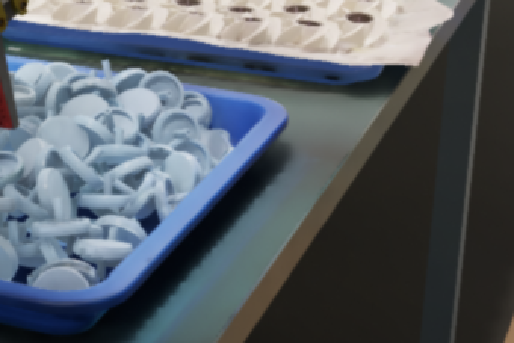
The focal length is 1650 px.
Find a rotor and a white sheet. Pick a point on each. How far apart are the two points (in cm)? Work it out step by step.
Rotor: pixel (245, 30), depth ≈ 121.7 cm
White sheet: pixel (399, 50), depth ≈ 121.4 cm
Offset in the image plane ≈ 11.4 cm
Depth offset = 121.7 − 121.4 = 0.3 cm
Distance = √(offset in the image plane² + depth offset²) = √(11.4² + 0.3²) = 11.4 cm
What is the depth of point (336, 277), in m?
2.601
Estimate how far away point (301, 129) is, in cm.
113.4
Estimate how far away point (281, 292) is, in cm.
254.5
